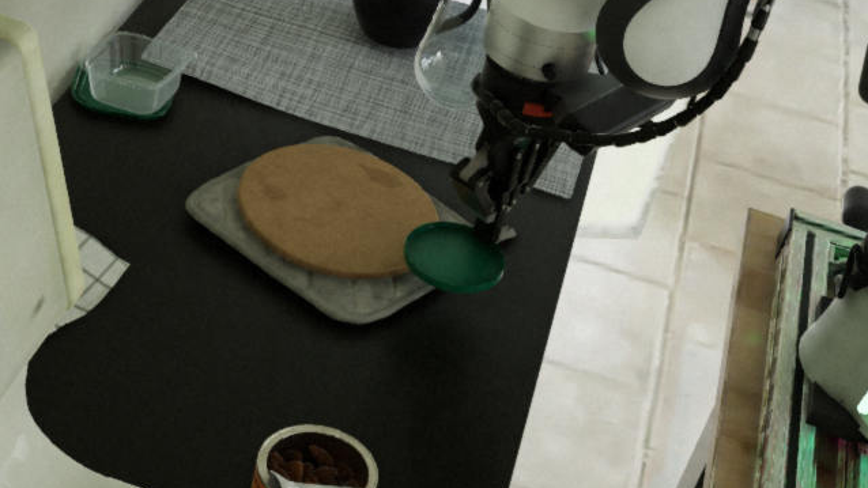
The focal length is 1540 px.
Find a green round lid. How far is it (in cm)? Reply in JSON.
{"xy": [444, 258], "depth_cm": 130.9}
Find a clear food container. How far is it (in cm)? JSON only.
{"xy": [157, 64], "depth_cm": 148.5}
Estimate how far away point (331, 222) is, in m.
1.351
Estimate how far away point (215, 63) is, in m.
1.541
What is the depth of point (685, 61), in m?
1.061
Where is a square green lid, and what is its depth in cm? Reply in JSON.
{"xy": [83, 91], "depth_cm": 145.7}
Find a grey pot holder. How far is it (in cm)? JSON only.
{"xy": [377, 292], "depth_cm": 130.9}
